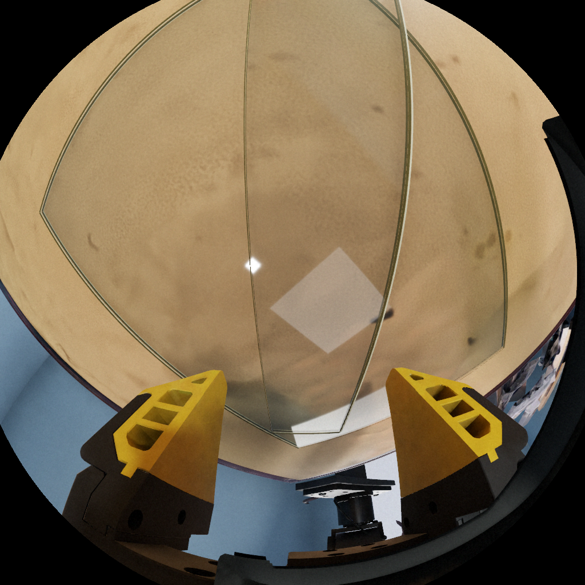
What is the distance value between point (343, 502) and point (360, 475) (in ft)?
0.209

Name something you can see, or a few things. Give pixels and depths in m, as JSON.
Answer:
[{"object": "clear glass strip", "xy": [342, 71], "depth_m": 0.043}]

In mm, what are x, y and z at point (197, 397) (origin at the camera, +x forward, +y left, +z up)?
(69, 34, -38)

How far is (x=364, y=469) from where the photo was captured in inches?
11.94

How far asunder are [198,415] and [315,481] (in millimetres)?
306

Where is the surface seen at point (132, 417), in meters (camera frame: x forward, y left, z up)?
(0.050, 0.052, -0.041)

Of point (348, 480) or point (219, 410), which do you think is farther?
point (348, 480)

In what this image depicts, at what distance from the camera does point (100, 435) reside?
0.038 meters

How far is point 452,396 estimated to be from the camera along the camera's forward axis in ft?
0.211

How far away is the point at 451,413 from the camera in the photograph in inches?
2.46

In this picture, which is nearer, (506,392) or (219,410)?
(219,410)

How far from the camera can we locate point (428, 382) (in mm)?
74

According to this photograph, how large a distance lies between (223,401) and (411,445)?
0.086 metres

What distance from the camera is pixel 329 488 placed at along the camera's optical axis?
0.225 meters

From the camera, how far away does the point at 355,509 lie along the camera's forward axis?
0.221 metres

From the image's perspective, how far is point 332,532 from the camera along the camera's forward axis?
19.7cm

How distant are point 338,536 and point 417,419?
1.119 ft

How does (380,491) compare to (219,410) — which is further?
(380,491)
